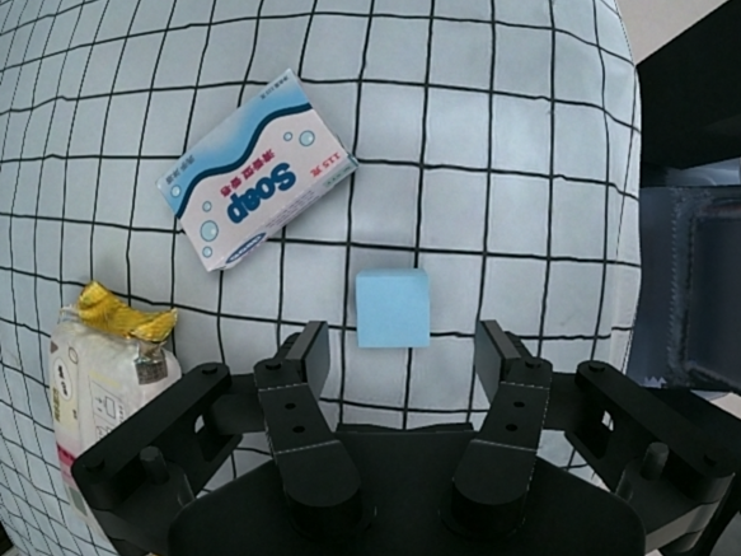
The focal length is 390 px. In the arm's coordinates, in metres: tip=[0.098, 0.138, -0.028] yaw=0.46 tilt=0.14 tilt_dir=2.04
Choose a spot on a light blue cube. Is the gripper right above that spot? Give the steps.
Light blue cube: pixel (390, 294)
Spot straight below the gripper: (402, 324)
Gap right in the picture ≈ -0.006 m
Gap up in the picture ≈ 0.015 m
Picture right, in the arm's axes = (cos(yaw), sin(yaw)) = (cos(0.46), sin(0.46)) = (0.896, 0.444)
Picture up, in the arm's axes = (-sin(yaw), cos(yaw)) = (-0.444, 0.896)
Move = gap right × picture right + gap up × picture up = -0.006 × (0.896, 0.444) + 0.015 × (-0.444, 0.896) = (-0.012, 0.011) m
Target = tip + move = (0.098, 0.138) + (-0.012, 0.011) = (0.086, 0.149) m
Distance to move = √((-0.012)² + 0.011²) = 0.016 m
Lined up (within 0.02 m)? 0.016 < 0.02, so yes
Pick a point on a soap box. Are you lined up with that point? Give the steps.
Soap box: pixel (238, 190)
Spot straight below the gripper: (402, 324)
Gap right in the picture ≈ -0.083 m
Gap up in the picture ≈ 0.065 m
Picture right, in the arm's axes = (cos(yaw), sin(yaw)) = (cos(0.46), sin(0.46)) = (0.896, 0.444)
Picture up, in the arm's axes = (-sin(yaw), cos(yaw)) = (-0.444, 0.896)
Move = gap right × picture right + gap up × picture up = -0.083 × (0.896, 0.444) + 0.065 × (-0.444, 0.896) = (-0.103, 0.021) m
Target = tip + move = (0.098, 0.138) + (-0.103, 0.021) = (-0.005, 0.159) m
Distance to move = √((-0.103)² + 0.021²) = 0.105 m
Lined up (within 0.02 m)? 0.105 ≥ 0.02, so no
